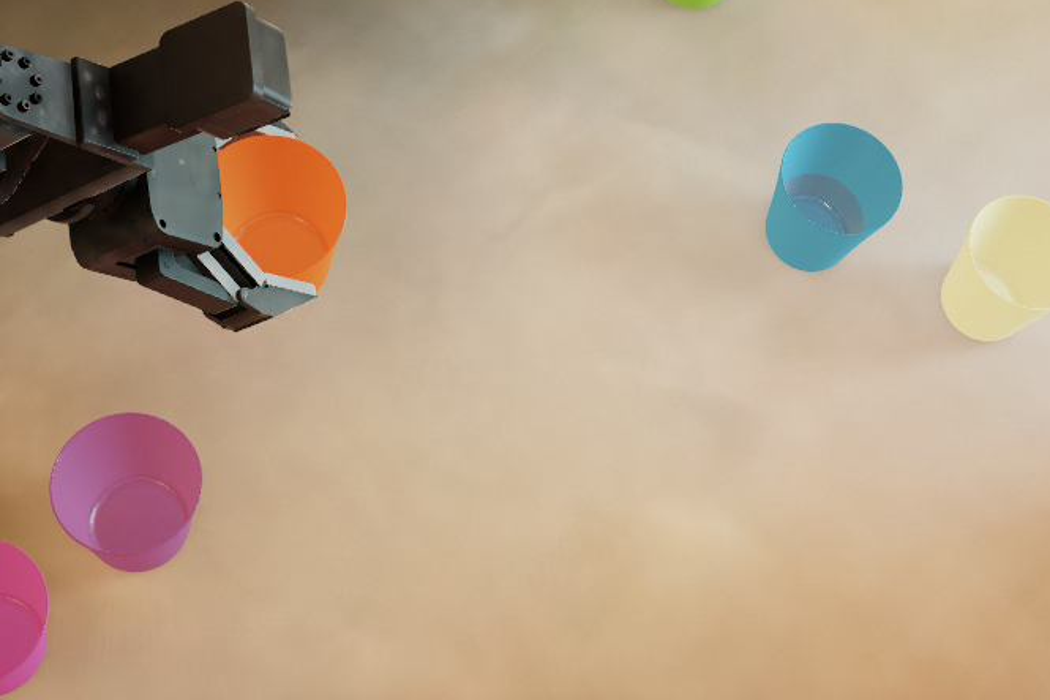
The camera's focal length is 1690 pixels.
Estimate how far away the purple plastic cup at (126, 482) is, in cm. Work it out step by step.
Actual size ≈ 8.0 cm
Edges: (100, 559), (150, 415)
Size in the image = √((150 - 100)² + (559 - 415)²) = 152 px
Depth = focal length · actual size / size in the image = 1690 · 8.0 / 152 = 88.9 cm
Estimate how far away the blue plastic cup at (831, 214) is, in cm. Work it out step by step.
Actual size ≈ 9.9 cm
Edges: (817, 271), (855, 126)
Size in the image = √((855 - 817)² + (271 - 126)²) = 150 px
Depth = focal length · actual size / size in the image = 1690 · 9.9 / 150 = 111.5 cm
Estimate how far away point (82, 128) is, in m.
0.705
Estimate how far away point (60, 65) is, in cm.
71.2
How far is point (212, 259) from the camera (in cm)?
81.2
